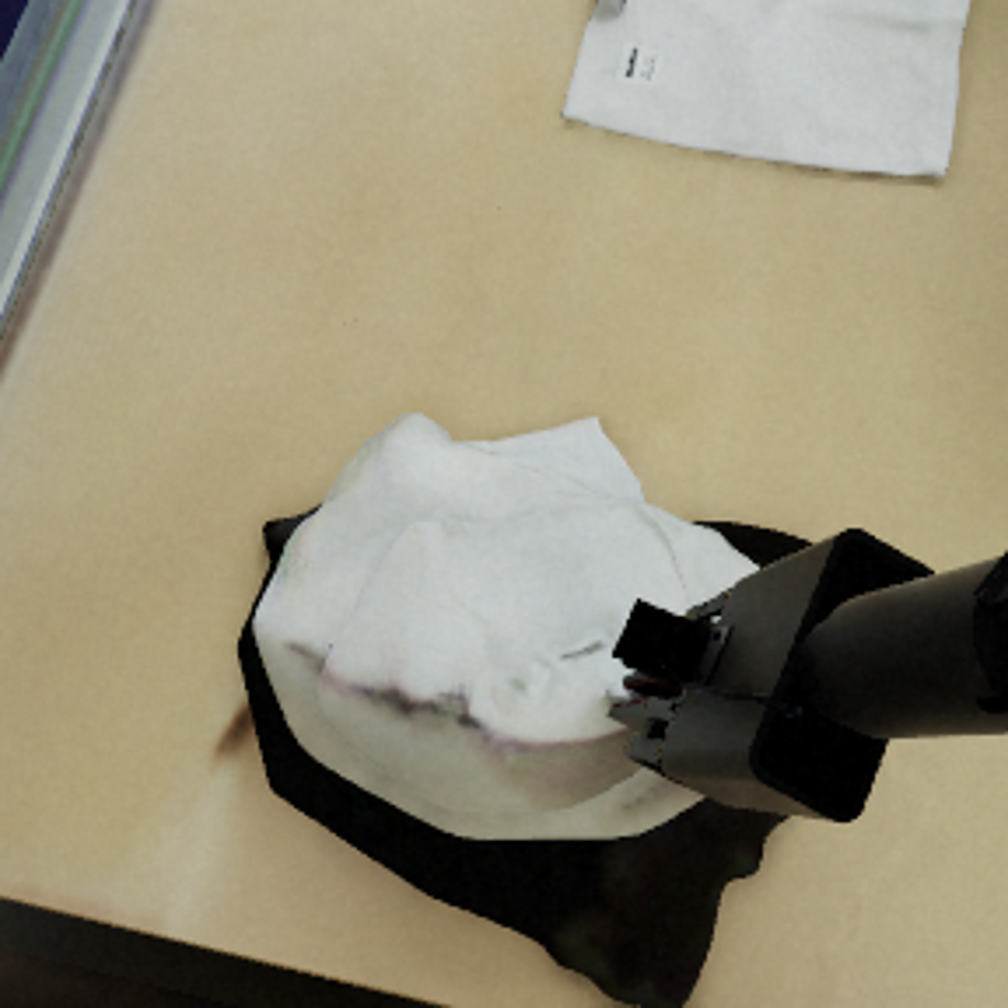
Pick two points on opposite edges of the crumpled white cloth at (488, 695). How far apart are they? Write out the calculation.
Physical size ≈ 18.1 cm
Opposite edges: (456, 811), (540, 511)
Size in pixels = √((540 − 456)² + (811 − 511)²) = 312 px
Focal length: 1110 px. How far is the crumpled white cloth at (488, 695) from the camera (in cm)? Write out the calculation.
Depth = focal length × physical size / size in pixels = 1110 × 18.1 / 312 = 64.4 cm
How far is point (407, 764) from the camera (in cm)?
62.2
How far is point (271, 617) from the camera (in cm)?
68.2
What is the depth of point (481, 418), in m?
0.801
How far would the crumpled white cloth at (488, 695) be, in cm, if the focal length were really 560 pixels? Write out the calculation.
Depth = focal length × physical size / size in pixels = 560 × 18.1 / 312 = 32.5 cm
